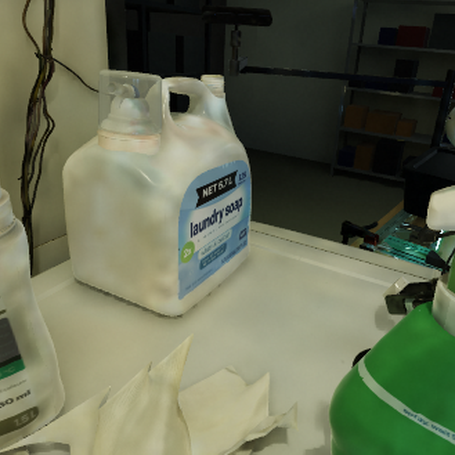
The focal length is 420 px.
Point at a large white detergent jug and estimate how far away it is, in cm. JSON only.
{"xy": [159, 231], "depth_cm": 42.7}
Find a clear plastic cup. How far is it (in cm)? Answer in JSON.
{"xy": [116, 114], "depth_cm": 41.0}
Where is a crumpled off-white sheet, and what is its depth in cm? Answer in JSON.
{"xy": [147, 400], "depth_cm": 25.7}
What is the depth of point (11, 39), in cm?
55.6
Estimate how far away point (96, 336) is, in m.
0.443
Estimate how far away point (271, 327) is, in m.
0.480
